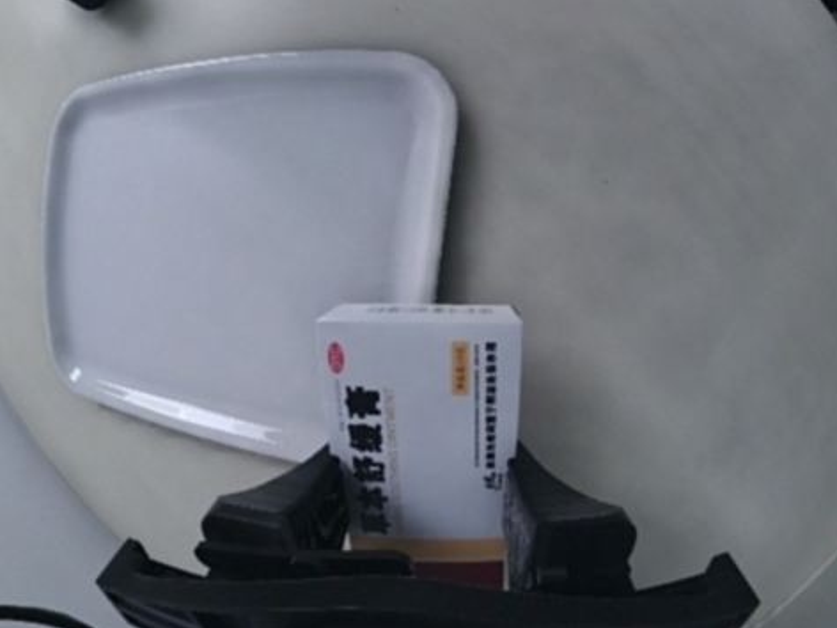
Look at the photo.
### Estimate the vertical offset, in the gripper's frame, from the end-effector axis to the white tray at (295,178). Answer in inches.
You'd move 4.2 in up.

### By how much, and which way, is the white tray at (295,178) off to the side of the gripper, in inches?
It comes to 2.4 in left.

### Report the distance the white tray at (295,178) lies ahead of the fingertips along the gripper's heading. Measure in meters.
Around 0.047 m to go.

